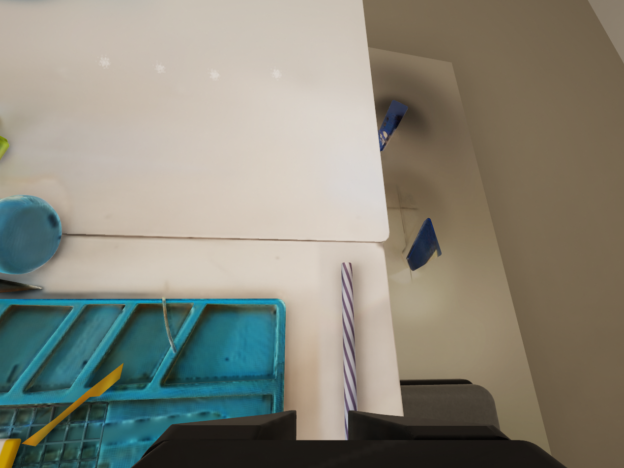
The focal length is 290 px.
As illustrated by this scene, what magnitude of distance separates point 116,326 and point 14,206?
7.6cm

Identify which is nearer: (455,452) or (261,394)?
(455,452)

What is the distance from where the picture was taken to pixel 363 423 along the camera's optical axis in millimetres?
88

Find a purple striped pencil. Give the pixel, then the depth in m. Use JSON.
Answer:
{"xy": [346, 292], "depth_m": 0.185}

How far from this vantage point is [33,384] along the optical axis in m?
0.143

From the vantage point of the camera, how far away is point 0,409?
138mm

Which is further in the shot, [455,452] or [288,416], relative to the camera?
[288,416]

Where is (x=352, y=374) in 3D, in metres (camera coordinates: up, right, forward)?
(-0.082, 0.023, 0.168)

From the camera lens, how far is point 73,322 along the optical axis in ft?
0.504

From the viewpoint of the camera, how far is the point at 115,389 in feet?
0.477

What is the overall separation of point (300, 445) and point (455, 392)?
0.861 metres

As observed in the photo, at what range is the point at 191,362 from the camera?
0.159 meters

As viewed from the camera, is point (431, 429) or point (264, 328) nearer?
point (431, 429)

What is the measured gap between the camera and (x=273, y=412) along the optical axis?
0.154 meters

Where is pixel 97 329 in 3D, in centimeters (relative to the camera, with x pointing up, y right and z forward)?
(-5.2, -11.6, 15.7)

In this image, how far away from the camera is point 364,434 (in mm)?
87

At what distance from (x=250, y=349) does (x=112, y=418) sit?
7.2 cm

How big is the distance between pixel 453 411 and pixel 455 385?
0.075 meters

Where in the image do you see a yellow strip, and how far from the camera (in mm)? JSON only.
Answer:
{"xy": [100, 388], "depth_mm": 142}
